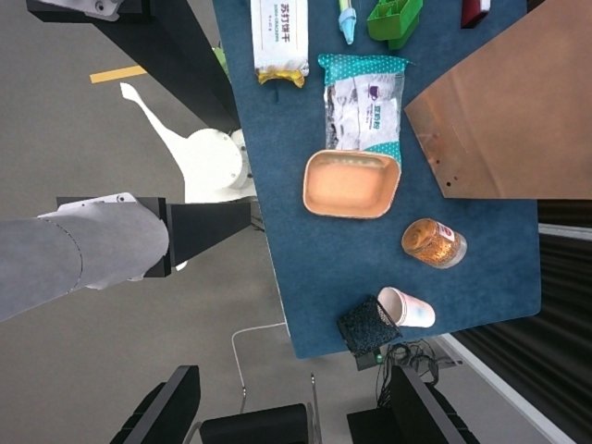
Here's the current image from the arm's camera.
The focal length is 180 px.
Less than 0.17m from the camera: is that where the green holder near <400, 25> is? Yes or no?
No
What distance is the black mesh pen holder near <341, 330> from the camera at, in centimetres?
35.6cm
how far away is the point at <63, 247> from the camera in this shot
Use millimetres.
216mm
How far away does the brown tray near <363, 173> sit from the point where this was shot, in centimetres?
34.0cm
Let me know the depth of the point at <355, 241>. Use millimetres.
392mm
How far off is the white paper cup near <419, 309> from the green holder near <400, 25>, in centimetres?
52.0cm
